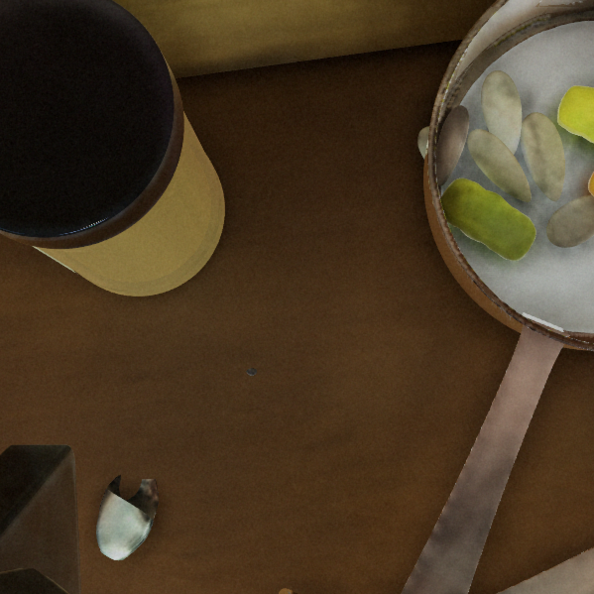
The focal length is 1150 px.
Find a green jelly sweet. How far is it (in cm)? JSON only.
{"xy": [499, 236], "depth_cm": 26.4}
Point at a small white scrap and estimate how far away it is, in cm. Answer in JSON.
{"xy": [120, 523], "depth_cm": 27.5}
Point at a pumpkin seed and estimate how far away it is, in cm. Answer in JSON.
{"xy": [580, 223], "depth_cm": 26.7}
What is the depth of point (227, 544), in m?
0.278
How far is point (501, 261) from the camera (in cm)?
27.2
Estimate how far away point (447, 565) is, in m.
0.234
